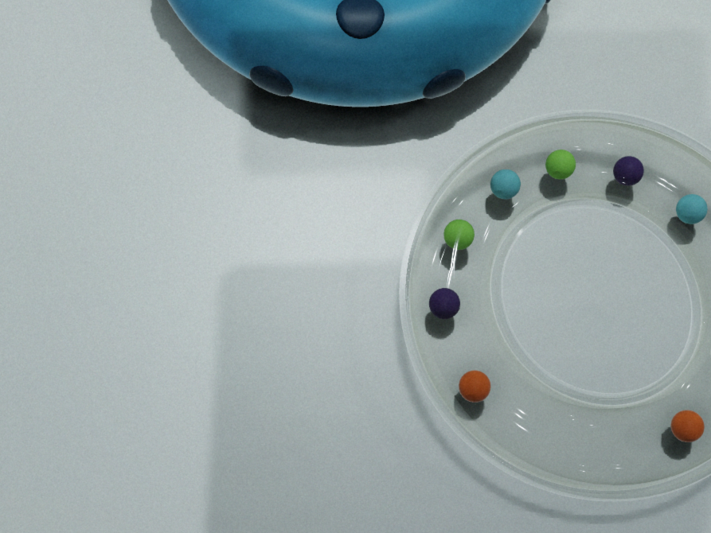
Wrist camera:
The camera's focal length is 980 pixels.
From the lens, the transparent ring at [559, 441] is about 0.185 metres away.
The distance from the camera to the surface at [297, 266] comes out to 0.216 metres.
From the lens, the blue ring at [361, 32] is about 0.203 metres away.
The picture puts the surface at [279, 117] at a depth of 0.227 metres.
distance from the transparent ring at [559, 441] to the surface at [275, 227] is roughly 0.078 metres
